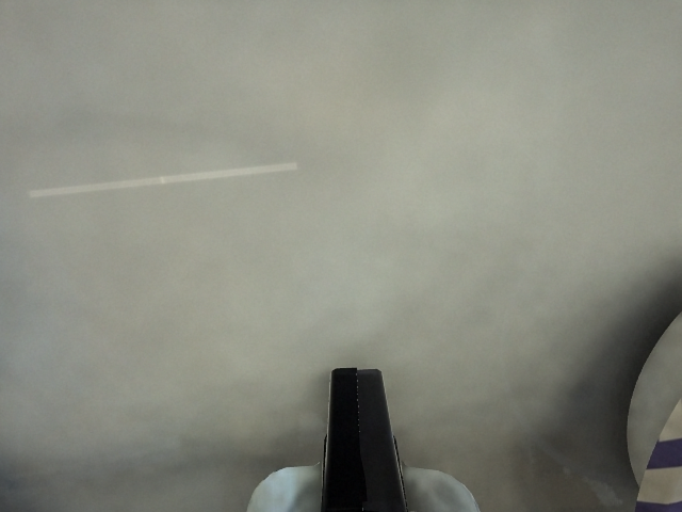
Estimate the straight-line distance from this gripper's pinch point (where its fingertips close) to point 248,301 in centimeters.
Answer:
3.9

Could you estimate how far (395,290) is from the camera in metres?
0.099

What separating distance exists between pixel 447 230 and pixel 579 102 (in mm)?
42

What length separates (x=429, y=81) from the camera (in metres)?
0.083

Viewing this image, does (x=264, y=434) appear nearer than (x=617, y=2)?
No

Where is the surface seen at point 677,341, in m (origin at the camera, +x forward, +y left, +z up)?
(0.091, -0.085, -0.022)

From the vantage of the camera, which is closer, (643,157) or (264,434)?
(643,157)

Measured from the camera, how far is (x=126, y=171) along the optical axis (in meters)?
0.089

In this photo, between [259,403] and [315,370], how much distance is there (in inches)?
0.82

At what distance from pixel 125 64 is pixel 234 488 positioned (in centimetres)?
12.6

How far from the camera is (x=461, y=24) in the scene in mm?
80

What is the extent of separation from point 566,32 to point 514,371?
88 millimetres

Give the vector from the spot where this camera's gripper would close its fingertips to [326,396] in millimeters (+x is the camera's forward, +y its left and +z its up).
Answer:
(16, 8, -5)

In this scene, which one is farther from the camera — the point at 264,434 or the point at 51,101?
the point at 264,434

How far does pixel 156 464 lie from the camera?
0.116 meters

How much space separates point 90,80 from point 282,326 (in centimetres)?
7.5

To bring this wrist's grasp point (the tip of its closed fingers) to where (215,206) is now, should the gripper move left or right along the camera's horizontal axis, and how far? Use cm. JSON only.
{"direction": "left", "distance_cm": 3.5}

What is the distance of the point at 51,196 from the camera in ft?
0.298

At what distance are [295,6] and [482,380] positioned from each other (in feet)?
0.356

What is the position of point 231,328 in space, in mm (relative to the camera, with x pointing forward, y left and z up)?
(102, 31, -20)

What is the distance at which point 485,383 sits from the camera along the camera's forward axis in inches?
4.24

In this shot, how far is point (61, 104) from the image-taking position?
8.4cm

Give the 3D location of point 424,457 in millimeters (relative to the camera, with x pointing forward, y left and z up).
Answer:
(116, -27, -64)

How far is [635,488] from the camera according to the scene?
0.394 ft

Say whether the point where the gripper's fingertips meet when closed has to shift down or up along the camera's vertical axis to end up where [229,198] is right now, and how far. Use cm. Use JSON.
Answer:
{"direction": "up", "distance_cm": 5.2}
